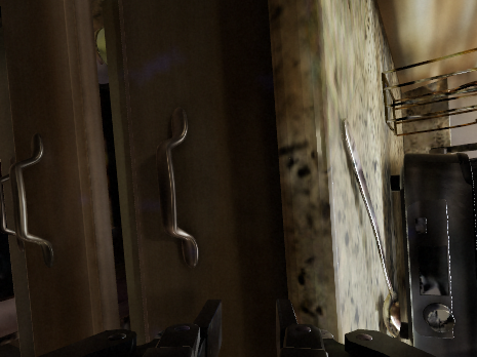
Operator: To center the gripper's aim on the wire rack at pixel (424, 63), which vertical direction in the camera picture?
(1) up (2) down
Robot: 1
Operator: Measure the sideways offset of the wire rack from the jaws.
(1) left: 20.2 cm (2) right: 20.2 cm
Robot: 2
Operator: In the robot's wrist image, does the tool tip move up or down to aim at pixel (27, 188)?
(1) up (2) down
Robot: 1
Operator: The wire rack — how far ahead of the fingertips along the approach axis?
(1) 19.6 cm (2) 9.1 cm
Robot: 1
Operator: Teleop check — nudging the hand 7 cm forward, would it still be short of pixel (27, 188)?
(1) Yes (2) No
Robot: 1
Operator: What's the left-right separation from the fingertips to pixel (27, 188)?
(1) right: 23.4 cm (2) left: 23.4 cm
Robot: 2
